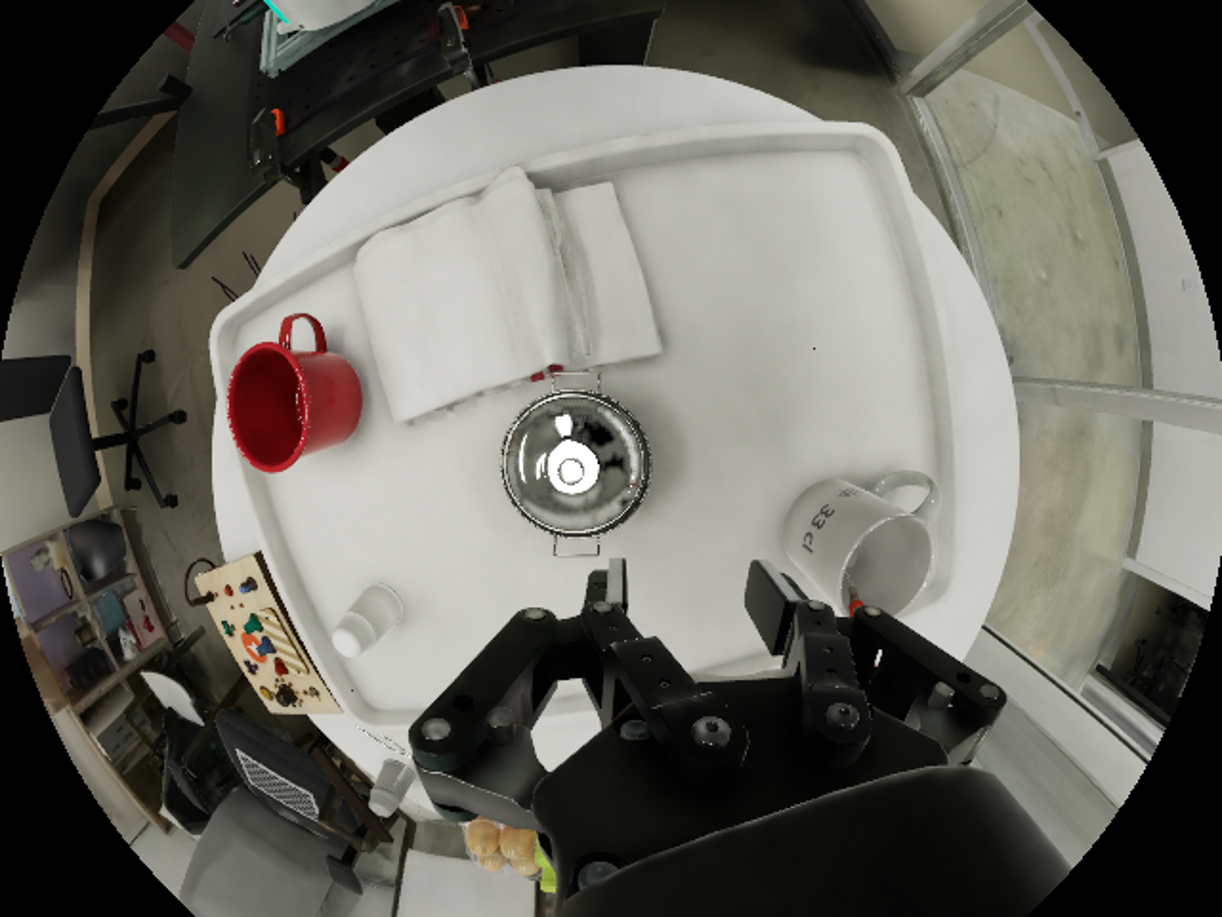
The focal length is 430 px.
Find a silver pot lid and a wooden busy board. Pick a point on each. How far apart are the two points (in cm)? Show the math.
Silver pot lid: pixel (571, 472), depth ≈ 25.6 cm
Wooden busy board: pixel (291, 690), depth ≈ 33.2 cm
Gap in the image plane ≈ 41.8 cm
Depth gap = 33.2 − 25.6 = 7.6 cm
Distance = √(gap in the image plane² + depth gap²) = √(41.8² + 7.6²) = 42.5 cm
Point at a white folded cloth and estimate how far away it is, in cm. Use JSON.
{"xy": [510, 251], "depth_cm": 25.0}
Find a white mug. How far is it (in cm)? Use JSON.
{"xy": [898, 532], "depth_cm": 26.4}
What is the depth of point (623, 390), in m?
0.301
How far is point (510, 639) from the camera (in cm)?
9.7
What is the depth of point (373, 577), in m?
0.330
